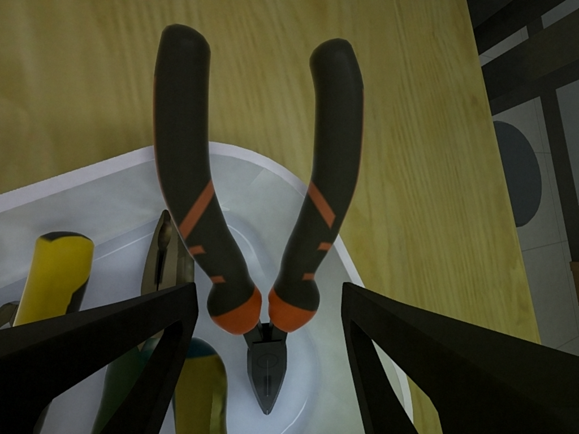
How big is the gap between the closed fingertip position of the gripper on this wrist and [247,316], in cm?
1.1

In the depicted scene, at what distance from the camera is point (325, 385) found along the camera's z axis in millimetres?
148

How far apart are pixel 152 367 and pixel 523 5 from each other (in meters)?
0.480

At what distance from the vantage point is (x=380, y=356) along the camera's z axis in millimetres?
115

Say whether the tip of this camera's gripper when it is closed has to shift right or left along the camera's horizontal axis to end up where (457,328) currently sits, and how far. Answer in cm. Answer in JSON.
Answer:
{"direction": "right", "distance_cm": 3.7}

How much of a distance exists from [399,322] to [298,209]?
0.217ft

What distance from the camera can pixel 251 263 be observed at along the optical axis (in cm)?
14.7

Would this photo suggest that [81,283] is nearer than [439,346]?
No

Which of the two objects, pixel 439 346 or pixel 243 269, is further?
pixel 243 269

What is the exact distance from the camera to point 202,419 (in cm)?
8.7

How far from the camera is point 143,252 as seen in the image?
127 mm

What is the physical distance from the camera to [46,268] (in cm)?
8.0

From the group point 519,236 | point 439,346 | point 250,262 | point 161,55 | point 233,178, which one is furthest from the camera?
point 519,236

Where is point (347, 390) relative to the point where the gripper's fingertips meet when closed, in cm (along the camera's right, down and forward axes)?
(3.7, 5.8, 3.6)

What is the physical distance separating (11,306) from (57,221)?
4.4 centimetres

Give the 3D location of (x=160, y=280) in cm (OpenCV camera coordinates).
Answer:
(-5.4, 2.7, 11.2)

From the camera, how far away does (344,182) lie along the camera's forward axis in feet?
0.266

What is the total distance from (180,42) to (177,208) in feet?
0.137

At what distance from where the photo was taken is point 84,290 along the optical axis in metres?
0.090

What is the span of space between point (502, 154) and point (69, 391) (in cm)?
98.8

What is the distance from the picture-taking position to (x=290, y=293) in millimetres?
98

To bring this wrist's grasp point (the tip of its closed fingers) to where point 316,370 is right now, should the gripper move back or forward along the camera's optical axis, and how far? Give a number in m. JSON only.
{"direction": "forward", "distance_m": 0.053}

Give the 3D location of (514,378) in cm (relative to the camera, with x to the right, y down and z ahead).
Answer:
(2.5, 1.8, 2.9)

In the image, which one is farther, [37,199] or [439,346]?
[37,199]

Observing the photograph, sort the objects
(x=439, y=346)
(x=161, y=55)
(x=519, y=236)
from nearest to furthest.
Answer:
(x=439, y=346), (x=161, y=55), (x=519, y=236)

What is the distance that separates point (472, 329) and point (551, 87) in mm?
431

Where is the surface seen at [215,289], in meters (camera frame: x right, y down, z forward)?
(-0.026, 0.026, 0.095)
